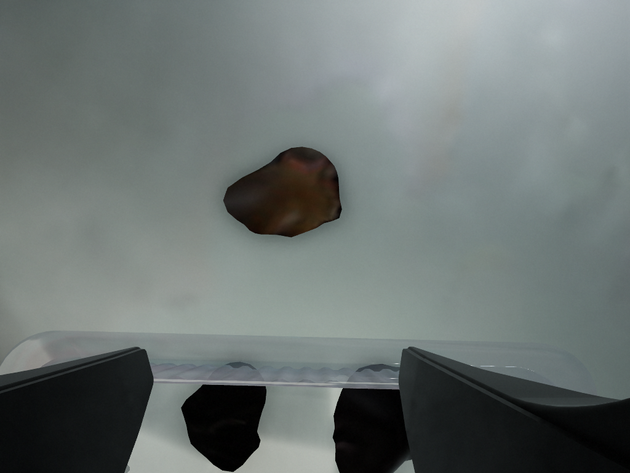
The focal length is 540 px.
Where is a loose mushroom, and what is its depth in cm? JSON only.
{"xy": [224, 419], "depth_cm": 18.4}
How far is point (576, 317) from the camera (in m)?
0.192
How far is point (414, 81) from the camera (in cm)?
17.5
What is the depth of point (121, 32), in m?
0.173
